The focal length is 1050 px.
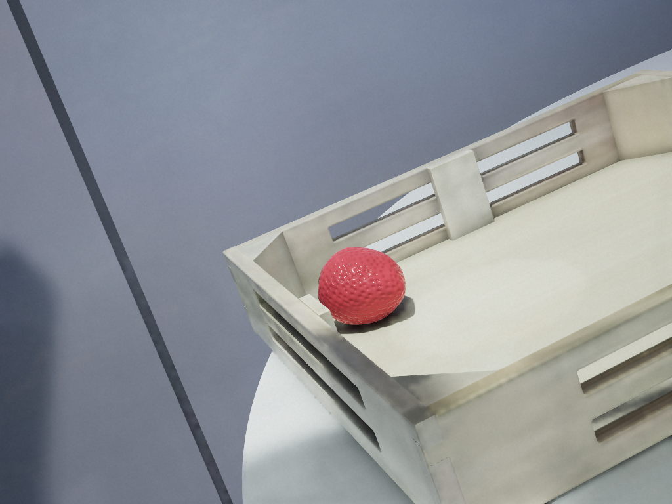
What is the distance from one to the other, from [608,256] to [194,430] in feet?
2.95

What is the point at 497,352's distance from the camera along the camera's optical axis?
0.49m

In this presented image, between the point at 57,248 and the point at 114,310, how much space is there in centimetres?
10.4

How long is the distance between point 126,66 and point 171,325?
0.32 metres

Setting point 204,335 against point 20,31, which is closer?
point 20,31

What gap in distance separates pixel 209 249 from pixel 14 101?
0.953ft

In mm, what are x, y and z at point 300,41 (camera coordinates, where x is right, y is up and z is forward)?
(-43, 258, 1288)

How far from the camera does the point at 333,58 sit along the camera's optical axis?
1306 mm

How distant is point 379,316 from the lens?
1.826 feet

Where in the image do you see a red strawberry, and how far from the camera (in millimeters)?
[369,287], 545 millimeters

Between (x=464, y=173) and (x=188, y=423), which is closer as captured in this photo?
(x=464, y=173)

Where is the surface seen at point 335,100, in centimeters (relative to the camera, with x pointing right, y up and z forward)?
(0.0, 19.0, 131.8)

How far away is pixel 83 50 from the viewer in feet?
3.96

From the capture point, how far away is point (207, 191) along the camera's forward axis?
1.29m

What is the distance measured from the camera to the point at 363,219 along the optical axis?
4.477 feet

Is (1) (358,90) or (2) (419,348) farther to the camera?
(1) (358,90)

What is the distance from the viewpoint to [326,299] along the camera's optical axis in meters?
0.56

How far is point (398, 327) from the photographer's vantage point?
55.0cm
